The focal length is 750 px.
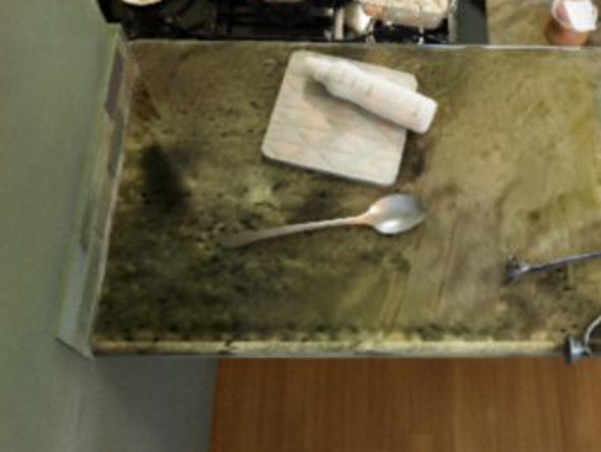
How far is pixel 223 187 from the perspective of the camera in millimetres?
1089

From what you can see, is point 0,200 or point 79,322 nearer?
point 0,200

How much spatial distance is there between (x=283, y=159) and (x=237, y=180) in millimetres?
73

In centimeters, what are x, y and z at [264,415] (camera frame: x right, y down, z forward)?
(-9.2, 49.3, 204.4)

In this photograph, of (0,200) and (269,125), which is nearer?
(0,200)

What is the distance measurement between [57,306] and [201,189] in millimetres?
269

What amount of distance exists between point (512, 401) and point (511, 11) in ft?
3.604

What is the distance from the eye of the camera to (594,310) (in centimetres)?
100.2

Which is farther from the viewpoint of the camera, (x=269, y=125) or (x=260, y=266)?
(x=269, y=125)

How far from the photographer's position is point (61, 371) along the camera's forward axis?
3.067 feet

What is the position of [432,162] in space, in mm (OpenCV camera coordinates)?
(195, -93, 1090)

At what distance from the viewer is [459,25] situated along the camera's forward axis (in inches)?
54.10

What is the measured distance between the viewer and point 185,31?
1.325 m

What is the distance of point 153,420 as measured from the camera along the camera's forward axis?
4.626 ft

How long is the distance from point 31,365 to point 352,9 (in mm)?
872

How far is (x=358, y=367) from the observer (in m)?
2.076

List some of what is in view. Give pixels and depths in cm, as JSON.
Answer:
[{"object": "small orange cup", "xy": [578, 15], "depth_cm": 126.5}]

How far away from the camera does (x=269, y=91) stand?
1.143m
